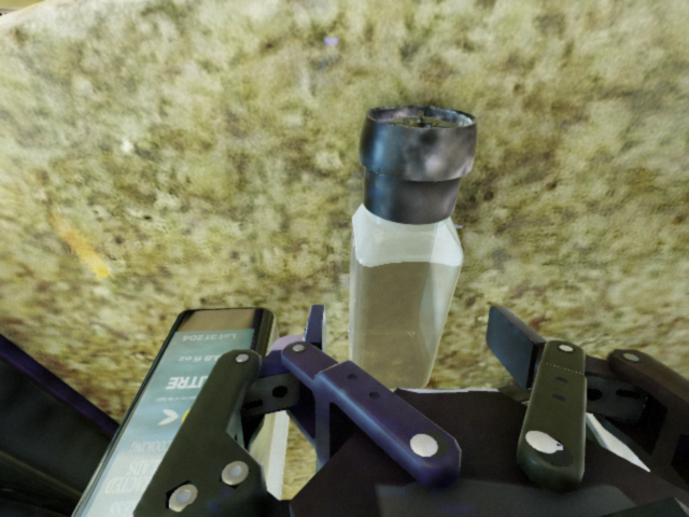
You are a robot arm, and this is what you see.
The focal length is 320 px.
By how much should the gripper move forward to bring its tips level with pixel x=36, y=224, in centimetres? about 3.9 centimetres
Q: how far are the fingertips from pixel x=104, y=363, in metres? about 0.267 metres
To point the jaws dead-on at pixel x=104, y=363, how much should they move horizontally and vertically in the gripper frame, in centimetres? left 23.7 centimetres / down 8.7 centimetres
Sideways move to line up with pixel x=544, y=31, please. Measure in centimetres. right 6.1 centimetres
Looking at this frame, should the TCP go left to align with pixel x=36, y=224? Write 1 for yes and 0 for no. 1
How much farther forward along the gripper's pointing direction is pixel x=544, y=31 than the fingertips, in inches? about 0.6 inches
